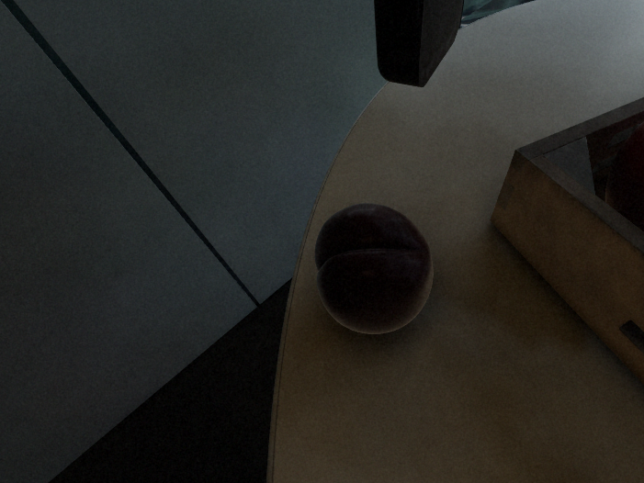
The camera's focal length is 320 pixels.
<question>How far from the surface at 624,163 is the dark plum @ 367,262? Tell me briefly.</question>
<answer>They're about 12.6 cm apart.</answer>
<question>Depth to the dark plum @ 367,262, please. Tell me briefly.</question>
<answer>Approximately 11.9 cm.</answer>
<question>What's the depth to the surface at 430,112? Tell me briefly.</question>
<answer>Maybe 24.3 cm.</answer>
